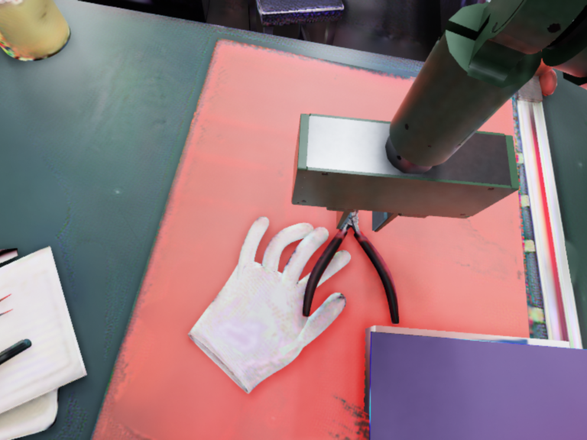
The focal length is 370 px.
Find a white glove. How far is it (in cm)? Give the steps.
Position in the image: (241, 323)
Opposite edges: (209, 357), (328, 235)
Size in the image = sqrt((328 - 209)^2 + (357 - 235)^2) = 170 px
True size: about 17.6 cm
Depth = focal length * true size / size in the image = 370 * 17.6 / 170 = 38.3 cm
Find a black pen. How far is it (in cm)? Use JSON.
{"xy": [11, 353], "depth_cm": 33.6}
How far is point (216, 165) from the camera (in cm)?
44.2
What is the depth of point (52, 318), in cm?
35.8
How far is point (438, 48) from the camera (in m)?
0.164
